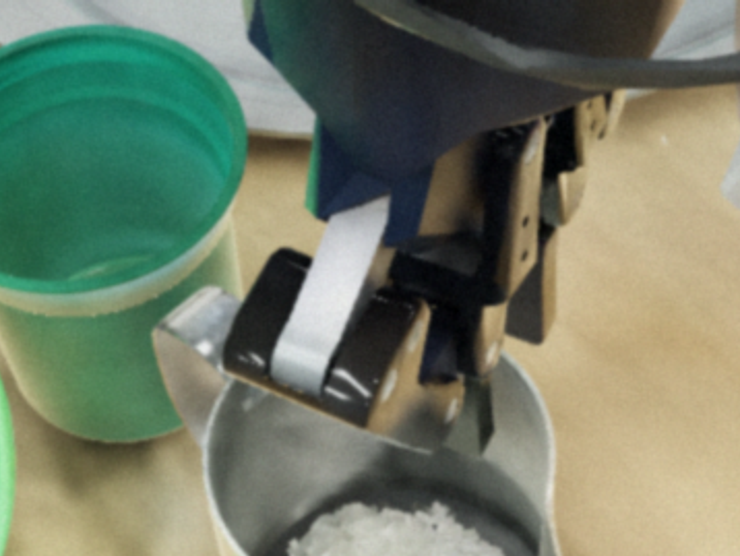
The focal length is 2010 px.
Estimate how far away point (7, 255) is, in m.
0.50
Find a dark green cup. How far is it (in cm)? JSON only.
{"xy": [58, 207], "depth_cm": 50.8}
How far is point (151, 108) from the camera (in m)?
0.48
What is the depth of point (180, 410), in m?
0.45
